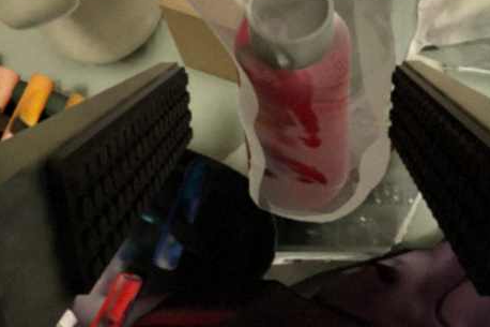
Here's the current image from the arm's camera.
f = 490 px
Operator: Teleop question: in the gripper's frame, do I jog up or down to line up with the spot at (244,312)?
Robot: down
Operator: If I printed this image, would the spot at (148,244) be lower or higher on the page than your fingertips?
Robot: Lower.
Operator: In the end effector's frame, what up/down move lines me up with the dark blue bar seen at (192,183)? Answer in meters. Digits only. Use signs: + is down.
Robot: +0.055
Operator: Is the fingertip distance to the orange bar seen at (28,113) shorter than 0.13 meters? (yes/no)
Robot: No.
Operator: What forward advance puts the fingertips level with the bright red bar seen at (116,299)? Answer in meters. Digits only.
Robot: 0.059
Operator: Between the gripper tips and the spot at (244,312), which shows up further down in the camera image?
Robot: The spot at (244,312).
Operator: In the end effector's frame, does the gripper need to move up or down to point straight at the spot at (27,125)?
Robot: down
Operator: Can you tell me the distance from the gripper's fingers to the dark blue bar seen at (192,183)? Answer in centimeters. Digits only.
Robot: 10.3
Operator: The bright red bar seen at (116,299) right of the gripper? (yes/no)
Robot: No.
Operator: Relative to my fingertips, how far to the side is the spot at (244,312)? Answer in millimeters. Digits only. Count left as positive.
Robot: +20
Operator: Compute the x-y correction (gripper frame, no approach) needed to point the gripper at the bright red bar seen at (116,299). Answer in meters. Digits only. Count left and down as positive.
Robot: (+0.081, +0.107)
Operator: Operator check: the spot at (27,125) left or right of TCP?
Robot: left
